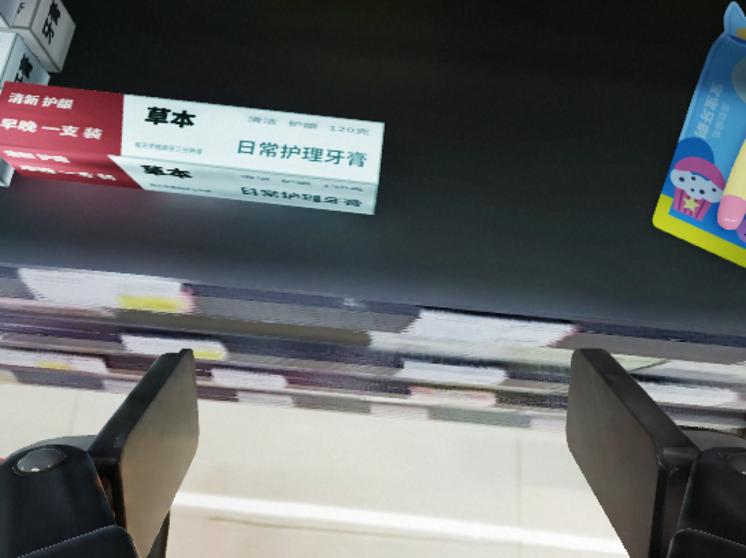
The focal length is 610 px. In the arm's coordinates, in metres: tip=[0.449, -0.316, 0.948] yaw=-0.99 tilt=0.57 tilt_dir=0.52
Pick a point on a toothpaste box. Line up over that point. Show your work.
Toothpaste box: at (34, 25)
Going straight down, the gripper lands at: (342, 448)
Error right in the image ≈ -0.200 m
Error up in the image ≈ 0.237 m
Image right, in the arm's axes = (cos(yaw), sin(yaw)) = (cos(-0.99), sin(-0.99)) = (0.549, -0.836)
Image up, in the arm's axes = (-sin(yaw), cos(yaw)) = (0.836, 0.549)
Move = error right * image right + error up * image up = -0.200 * (0.549, -0.836) + 0.237 * (0.836, 0.549) = (0.088, 0.297) m
Target = tip + move = (0.449, -0.316) + (0.088, 0.297) = (0.537, -0.019) m
Length of the move = sqrt(0.088^2 + 0.297^2) = 0.310 m
Lined up before the move (within 0.02 m)? 0.310 >= 0.02, so no
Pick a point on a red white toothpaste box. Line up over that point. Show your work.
Red white toothpaste box: at (85, 147)
Going straight down, the gripper lands at: (342, 448)
Error right in the image ≈ -0.155 m
Error up in the image ≈ 0.151 m
Image right, in the arm's axes = (cos(yaw), sin(yaw)) = (cos(-0.99), sin(-0.99)) = (0.549, -0.836)
Image up, in the arm's axes = (-sin(yaw), cos(yaw)) = (0.836, 0.549)
Move = error right * image right + error up * image up = -0.155 * (0.549, -0.836) + 0.151 * (0.836, 0.549) = (0.041, 0.212) m
Target = tip + move = (0.449, -0.316) + (0.041, 0.212) = (0.490, -0.104) m
Length of the move = sqrt(0.041^2 + 0.212^2) = 0.216 m
Lined up before the move (within 0.02 m)? 0.216 >= 0.02, so no
